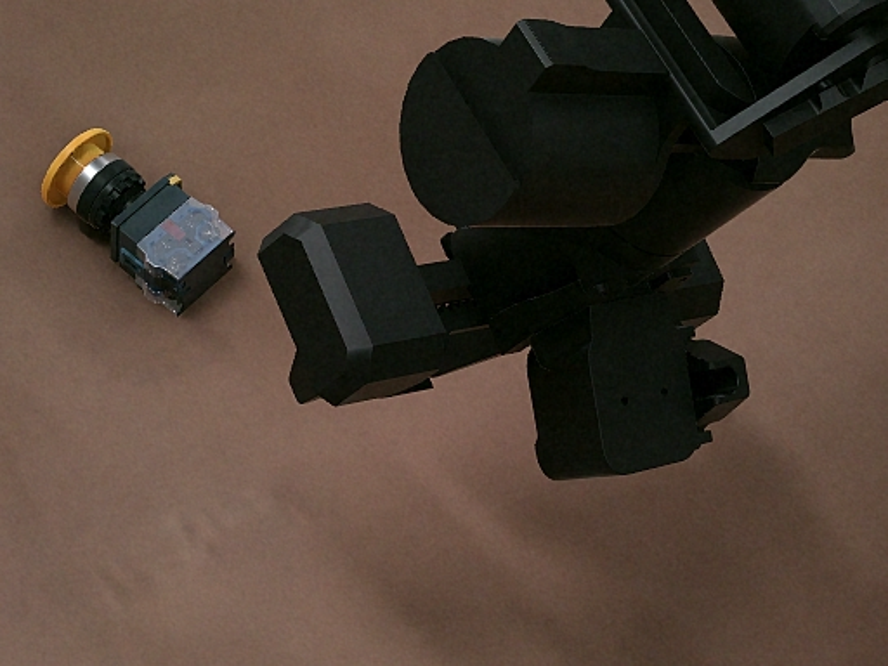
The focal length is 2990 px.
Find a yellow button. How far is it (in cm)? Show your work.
Position in the image: (108, 188)
Edge pixels: (65, 145), (214, 284)
Span in pixels = sqrt((214 - 65)**2 + (284 - 145)**2) = 204 px
True span ~ 8.3 cm
Depth = focal length * true span / span in pixels = 2990 * 8.3 / 204 = 121.7 cm
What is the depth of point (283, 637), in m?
1.147
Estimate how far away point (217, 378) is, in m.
1.208
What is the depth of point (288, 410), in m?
1.202
